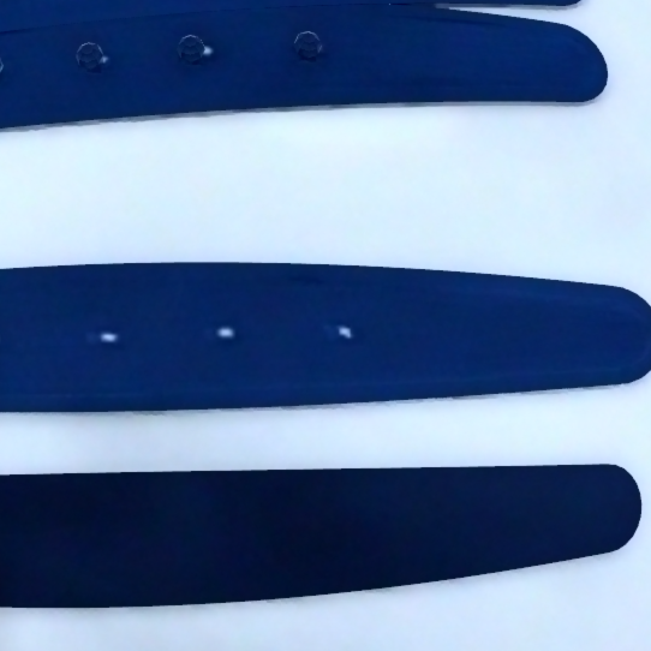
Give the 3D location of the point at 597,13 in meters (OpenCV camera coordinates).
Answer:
(0.110, -0.123, 0.268)

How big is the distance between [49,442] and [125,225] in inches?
2.86

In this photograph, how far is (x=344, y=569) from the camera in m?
0.217

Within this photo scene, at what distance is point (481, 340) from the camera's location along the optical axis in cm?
23.4

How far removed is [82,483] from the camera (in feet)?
0.696

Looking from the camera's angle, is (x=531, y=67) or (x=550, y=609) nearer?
(x=550, y=609)

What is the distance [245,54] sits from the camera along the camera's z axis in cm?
24.2

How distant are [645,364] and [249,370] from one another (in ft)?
0.441

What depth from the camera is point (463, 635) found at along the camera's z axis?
0.220 meters

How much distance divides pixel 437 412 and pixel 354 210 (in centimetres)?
6.9

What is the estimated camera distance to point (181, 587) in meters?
0.210

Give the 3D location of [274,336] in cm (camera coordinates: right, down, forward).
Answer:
(-1.5, 0.3, 22.6)

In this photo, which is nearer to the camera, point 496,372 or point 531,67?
point 496,372

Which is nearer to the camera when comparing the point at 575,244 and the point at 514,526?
the point at 514,526

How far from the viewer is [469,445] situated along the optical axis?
0.231 meters

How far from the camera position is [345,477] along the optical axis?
8.75 inches

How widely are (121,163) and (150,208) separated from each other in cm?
1.9
